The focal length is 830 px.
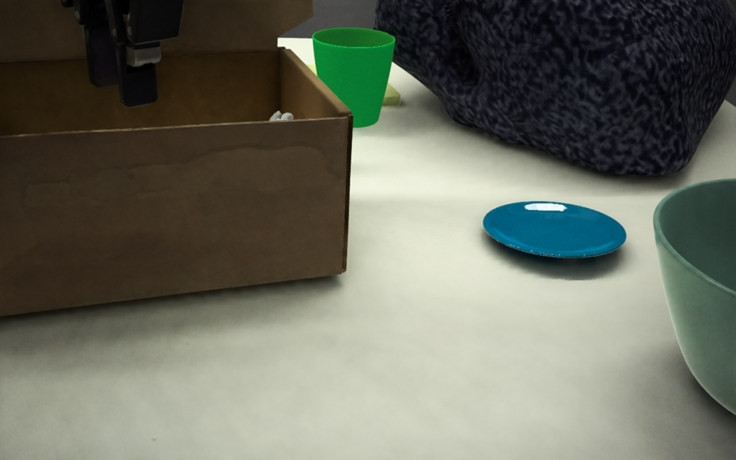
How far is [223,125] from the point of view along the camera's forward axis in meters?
0.454

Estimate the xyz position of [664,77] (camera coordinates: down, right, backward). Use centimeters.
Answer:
(-12.0, 23.3, -65.2)

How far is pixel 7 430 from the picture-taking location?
39.5 cm

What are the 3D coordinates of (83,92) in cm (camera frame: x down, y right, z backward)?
(-9.6, -19.7, -57.7)

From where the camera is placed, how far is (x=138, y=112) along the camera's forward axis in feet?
1.951

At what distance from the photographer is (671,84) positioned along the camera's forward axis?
0.657 metres

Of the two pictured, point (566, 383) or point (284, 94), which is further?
point (284, 94)

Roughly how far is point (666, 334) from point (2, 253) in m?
0.379

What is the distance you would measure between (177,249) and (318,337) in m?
0.096

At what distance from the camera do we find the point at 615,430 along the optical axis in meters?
0.412

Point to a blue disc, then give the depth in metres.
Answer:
(557, 230), 0.597 metres

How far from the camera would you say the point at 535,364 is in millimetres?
459

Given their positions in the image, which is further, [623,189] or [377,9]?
[377,9]

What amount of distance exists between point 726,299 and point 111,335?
320 millimetres

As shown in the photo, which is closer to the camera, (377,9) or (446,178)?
(446,178)

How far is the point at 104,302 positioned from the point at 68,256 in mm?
37

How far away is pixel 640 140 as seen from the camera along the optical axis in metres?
0.673

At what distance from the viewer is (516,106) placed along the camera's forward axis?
71.3 cm
